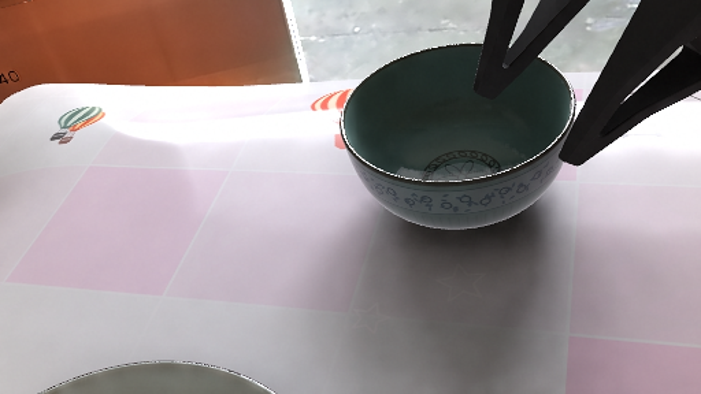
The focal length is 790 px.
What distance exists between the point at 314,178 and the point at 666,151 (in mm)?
185

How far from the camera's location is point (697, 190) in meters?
0.38

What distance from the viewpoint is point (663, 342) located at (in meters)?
0.32

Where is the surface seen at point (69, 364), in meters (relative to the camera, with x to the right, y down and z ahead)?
(-0.131, 0.078, 0.365)

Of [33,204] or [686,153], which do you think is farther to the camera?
[33,204]

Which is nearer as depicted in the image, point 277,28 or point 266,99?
point 266,99

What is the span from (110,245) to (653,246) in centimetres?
27.5

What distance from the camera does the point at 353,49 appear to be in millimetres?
1427

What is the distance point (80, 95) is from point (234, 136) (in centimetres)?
17.5

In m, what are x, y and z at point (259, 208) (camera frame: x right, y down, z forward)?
(-0.049, 0.006, 0.424)

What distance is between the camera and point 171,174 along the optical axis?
0.46 meters

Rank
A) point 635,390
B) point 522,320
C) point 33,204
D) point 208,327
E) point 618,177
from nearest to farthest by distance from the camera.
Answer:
point 635,390
point 522,320
point 208,327
point 618,177
point 33,204

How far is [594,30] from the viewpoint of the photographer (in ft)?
4.38

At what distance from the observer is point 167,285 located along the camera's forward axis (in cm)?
39.2

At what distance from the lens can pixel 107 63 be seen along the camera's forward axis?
945 millimetres

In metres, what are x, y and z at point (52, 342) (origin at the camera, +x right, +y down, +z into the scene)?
(-0.143, 0.070, 0.377)

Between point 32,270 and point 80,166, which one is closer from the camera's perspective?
point 32,270

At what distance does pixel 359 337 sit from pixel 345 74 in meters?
1.06

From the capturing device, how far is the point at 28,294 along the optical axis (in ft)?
1.33

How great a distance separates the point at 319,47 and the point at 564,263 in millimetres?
1150

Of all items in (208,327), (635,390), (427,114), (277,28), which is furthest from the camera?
(277,28)

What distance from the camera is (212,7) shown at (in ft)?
3.03

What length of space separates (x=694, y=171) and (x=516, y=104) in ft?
0.31
